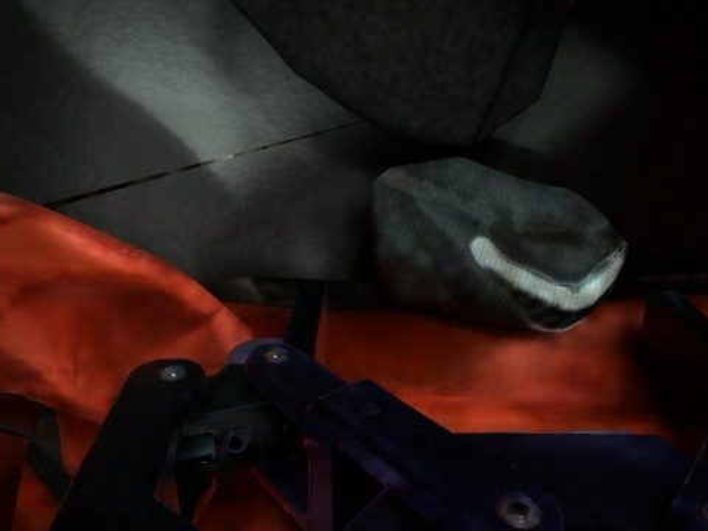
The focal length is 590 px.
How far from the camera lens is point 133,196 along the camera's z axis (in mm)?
180

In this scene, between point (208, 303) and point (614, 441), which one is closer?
point (614, 441)

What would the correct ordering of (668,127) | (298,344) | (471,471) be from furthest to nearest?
1. (668,127)
2. (298,344)
3. (471,471)

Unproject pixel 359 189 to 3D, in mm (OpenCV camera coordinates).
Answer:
(2, -23, 175)

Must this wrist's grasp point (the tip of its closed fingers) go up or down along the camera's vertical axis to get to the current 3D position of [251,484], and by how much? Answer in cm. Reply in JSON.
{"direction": "down", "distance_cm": 4.1}

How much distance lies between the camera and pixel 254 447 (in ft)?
0.372

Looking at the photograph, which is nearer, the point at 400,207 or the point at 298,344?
the point at 298,344

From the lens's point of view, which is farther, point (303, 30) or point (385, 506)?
point (303, 30)

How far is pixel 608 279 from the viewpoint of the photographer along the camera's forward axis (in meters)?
0.156

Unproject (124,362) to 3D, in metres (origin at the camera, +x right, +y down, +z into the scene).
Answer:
(-0.055, 0.023, 0.142)

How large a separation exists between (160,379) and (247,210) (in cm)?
8.2

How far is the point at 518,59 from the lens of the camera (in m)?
0.142

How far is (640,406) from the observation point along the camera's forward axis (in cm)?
15.1

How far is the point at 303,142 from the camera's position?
0.569 feet

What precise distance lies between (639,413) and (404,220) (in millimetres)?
78

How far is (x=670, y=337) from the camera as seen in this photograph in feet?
0.469

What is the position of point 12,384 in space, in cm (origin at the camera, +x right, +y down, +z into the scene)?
(-8.3, 2.9, 14.4)

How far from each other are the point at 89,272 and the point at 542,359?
0.119 metres

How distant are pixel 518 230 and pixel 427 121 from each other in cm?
3.6

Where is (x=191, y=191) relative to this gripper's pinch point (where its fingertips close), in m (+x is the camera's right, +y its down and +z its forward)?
(-0.085, -0.033, 0.008)

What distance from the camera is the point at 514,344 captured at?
167 millimetres

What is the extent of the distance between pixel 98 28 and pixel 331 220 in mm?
84

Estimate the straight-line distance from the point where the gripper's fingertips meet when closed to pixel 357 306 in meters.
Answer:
0.035

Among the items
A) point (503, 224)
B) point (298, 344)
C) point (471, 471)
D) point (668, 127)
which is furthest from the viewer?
point (668, 127)

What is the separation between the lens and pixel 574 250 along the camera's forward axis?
0.156 metres

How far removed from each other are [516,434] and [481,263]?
59mm

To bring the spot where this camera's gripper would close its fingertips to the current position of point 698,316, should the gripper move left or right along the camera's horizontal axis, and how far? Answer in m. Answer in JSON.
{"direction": "right", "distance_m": 0.046}
